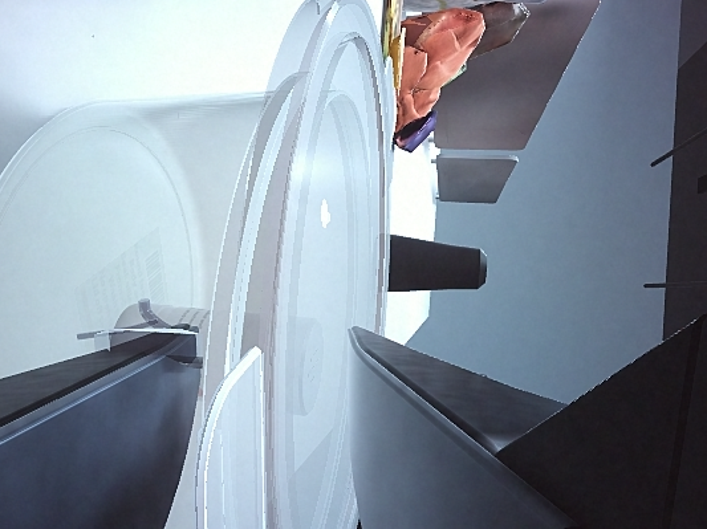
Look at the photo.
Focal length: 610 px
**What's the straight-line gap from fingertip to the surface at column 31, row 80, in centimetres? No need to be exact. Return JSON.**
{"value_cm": 11}

